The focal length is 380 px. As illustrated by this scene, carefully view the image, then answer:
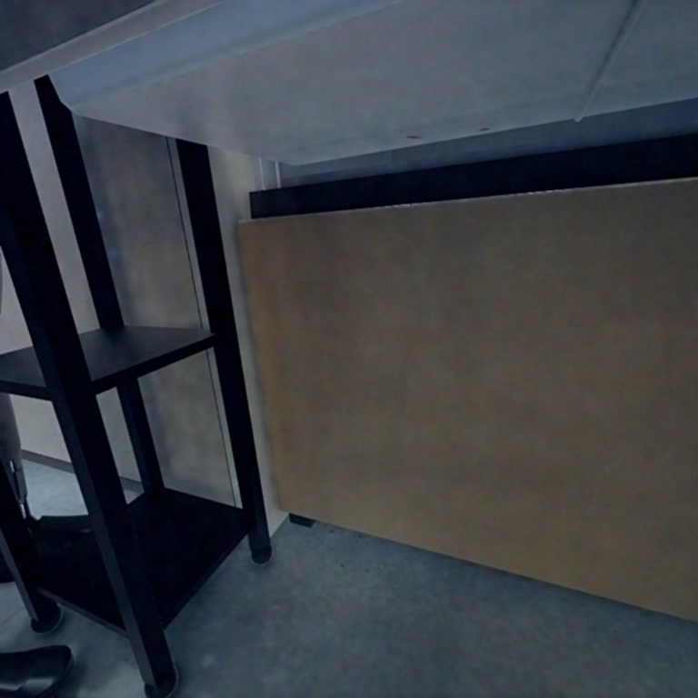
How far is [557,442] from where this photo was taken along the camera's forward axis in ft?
1.48

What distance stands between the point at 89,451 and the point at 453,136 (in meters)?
0.47

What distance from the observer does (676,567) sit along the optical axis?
1.444 feet

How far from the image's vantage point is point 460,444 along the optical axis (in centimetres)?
50.3

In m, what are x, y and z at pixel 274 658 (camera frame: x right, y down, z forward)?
(-0.095, 0.393, 0.483)

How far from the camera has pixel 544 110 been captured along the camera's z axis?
0.33 meters

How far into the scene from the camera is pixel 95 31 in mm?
138

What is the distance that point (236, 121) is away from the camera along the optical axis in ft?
0.96

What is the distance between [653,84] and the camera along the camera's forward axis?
28.3 centimetres

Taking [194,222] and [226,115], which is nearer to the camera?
[226,115]

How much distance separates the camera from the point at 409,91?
25.8 cm

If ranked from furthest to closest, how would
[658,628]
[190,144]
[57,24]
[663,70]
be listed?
[658,628] → [190,144] → [663,70] → [57,24]

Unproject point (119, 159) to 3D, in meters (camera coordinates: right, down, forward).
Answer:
(-0.335, -0.277, 0.555)

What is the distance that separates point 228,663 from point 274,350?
0.41 metres

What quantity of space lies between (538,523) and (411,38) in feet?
1.74

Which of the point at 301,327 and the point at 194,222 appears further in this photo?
the point at 301,327

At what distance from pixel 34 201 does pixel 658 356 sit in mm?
579

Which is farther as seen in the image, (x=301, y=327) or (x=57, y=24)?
(x=301, y=327)

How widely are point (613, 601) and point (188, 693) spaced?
56.3 cm

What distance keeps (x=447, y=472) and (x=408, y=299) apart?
24.4cm

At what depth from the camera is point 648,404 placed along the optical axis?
40.2cm

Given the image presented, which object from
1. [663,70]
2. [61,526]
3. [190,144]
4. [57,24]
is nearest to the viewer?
[57,24]

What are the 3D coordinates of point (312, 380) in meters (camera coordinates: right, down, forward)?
(-0.055, 0.047, 0.567)
